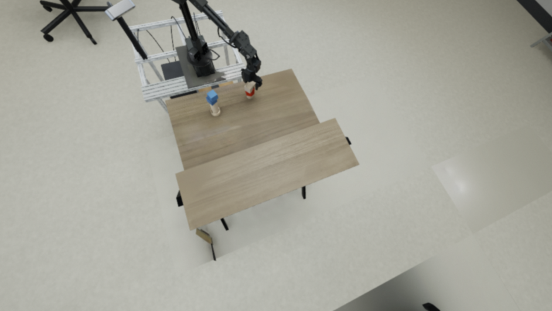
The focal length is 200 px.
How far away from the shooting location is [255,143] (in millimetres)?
889

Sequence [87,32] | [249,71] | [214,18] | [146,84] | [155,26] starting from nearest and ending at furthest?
1. [214,18]
2. [249,71]
3. [146,84]
4. [155,26]
5. [87,32]

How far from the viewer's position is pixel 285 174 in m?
0.72

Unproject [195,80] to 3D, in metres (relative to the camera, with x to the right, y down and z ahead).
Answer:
(-0.387, -0.359, 0.950)

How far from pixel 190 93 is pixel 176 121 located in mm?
427

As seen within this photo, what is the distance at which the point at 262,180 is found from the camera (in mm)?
704

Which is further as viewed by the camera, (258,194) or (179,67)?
(179,67)

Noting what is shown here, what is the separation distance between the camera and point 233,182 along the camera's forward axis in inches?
27.16

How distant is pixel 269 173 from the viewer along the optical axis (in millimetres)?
714

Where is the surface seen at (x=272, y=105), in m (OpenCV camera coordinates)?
(-0.015, -0.238, 0.960)

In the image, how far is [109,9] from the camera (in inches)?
22.86

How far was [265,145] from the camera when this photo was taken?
747 millimetres

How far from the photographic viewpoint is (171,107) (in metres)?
0.90

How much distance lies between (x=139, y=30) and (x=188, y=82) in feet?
1.43

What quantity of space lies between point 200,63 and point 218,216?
2.204 feet

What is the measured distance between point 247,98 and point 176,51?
0.45m

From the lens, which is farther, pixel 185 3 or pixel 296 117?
pixel 296 117

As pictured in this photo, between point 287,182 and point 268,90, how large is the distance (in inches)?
19.98

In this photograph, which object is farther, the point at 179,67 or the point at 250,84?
the point at 179,67

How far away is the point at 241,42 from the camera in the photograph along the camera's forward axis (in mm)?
680

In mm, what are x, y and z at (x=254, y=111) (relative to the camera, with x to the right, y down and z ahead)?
(-101, -206, 938)

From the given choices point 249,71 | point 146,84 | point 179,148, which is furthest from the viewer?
point 146,84

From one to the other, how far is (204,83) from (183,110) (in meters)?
0.17
